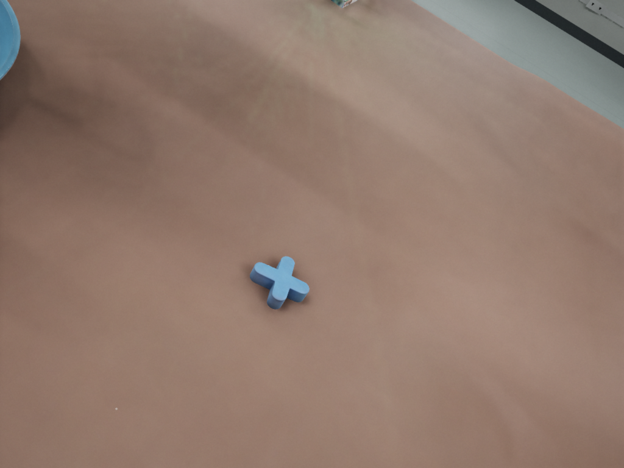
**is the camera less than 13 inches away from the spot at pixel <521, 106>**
No

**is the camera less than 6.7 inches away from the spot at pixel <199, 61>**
No

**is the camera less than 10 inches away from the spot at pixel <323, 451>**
Yes

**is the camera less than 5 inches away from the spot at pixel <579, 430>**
No

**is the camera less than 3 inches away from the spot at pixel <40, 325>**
No

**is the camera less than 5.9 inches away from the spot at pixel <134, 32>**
No

